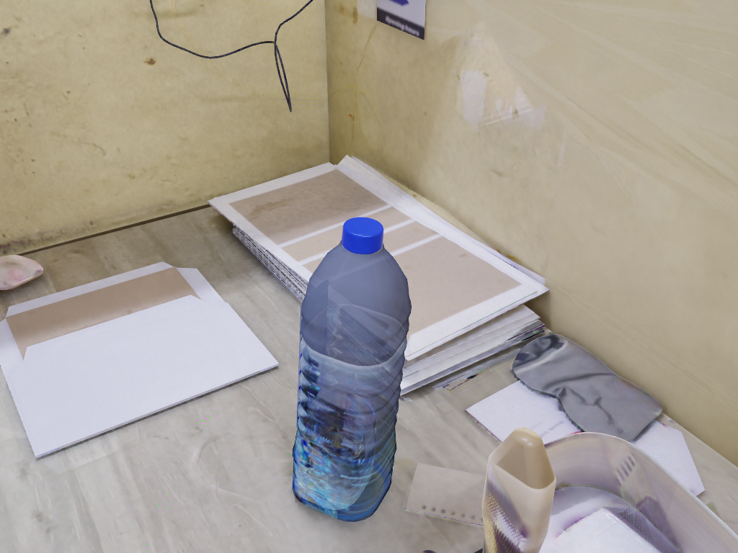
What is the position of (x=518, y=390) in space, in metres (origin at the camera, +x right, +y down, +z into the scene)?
(0.158, 0.121, 0.831)

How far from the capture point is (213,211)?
1164mm

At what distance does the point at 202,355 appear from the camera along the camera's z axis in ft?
2.86

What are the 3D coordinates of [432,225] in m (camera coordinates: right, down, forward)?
(0.082, -0.066, 1.017)

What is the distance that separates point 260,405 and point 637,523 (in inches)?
15.22

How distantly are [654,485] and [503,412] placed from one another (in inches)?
9.11

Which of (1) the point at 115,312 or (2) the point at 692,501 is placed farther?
(1) the point at 115,312

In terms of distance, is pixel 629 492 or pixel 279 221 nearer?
pixel 629 492

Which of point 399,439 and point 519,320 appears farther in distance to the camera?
point 519,320

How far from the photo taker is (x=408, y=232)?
100.1 cm

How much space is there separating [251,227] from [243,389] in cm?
25.2

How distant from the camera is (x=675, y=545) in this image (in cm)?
57.9

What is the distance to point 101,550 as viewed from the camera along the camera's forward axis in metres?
0.66

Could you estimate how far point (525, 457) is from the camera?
1.440 ft

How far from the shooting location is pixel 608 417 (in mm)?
783

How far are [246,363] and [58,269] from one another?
0.34m

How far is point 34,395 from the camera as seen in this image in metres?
0.81
